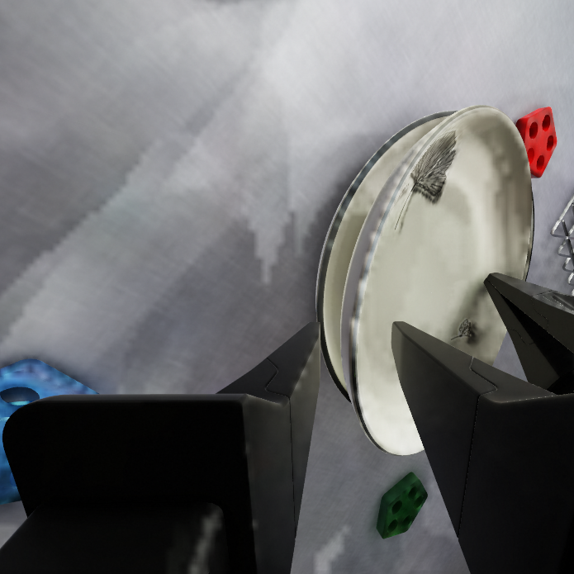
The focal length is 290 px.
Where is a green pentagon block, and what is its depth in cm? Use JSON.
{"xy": [411, 500], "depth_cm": 24.4}
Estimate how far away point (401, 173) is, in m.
0.097
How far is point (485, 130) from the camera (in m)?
0.144
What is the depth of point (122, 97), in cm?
10.1
